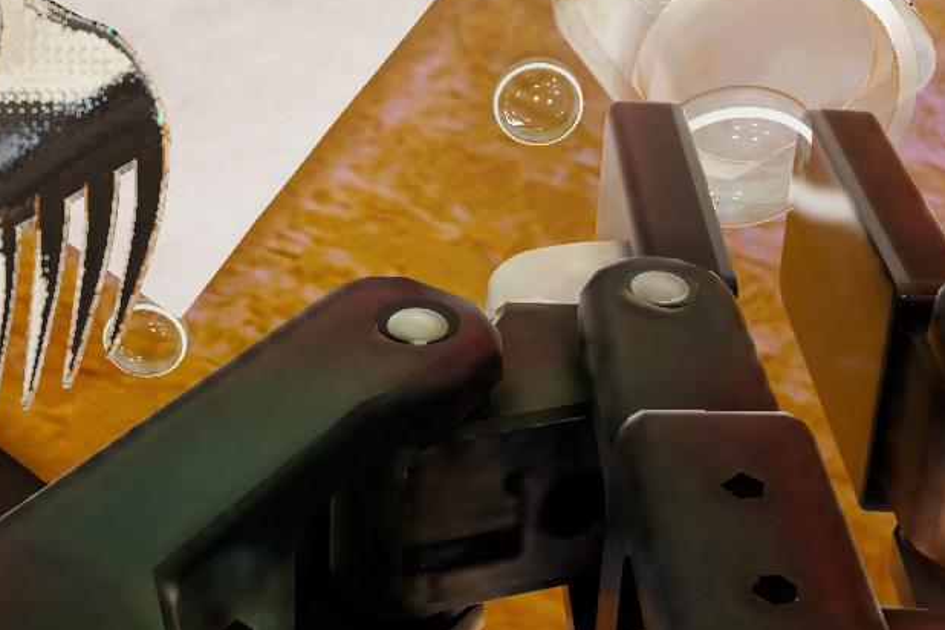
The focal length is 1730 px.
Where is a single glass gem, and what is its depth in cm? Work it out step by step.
Location: (532, 87)
Endpoints: (506, 133), (570, 68)
Apparent size = sqrt((570 - 506)**2 + (133 - 68)**2) = 91 px
Physical size ~ 1.7 cm
Depth = focal length * physical size / apparent size = 1730 * 1.7 / 91 = 32.3 cm
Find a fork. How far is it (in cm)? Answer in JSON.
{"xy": [35, 136], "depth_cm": 21.0}
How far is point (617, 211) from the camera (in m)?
0.157
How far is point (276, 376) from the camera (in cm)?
11.5
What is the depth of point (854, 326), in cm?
14.8
